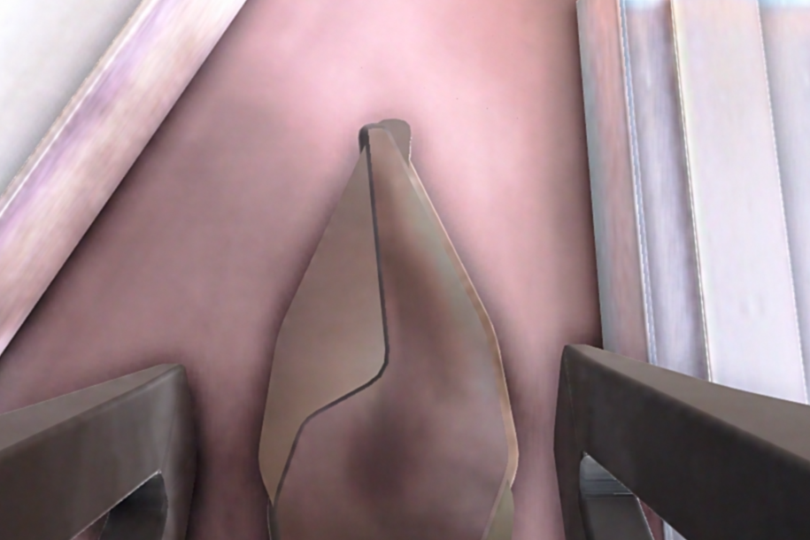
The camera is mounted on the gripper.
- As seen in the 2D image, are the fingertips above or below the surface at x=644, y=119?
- below
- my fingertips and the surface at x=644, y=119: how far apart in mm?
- 54 millimeters
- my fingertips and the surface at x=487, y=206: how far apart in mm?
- 32 millimeters
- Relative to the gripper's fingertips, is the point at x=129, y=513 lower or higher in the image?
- lower
